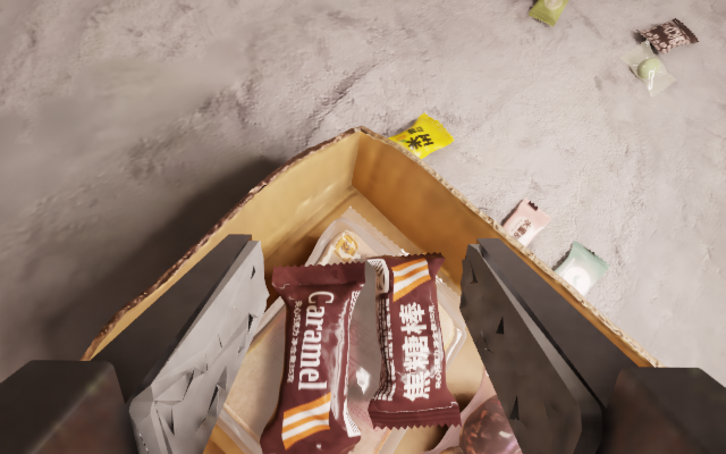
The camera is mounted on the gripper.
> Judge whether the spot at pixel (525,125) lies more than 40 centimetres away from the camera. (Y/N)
N.
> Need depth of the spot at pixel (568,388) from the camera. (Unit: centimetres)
Looks like 3.6 centimetres.
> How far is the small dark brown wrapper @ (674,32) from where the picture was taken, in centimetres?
Depth: 30.7 centimetres.
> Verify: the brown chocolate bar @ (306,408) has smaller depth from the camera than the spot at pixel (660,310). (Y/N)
Y.
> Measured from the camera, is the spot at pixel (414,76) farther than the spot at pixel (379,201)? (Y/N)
Y.
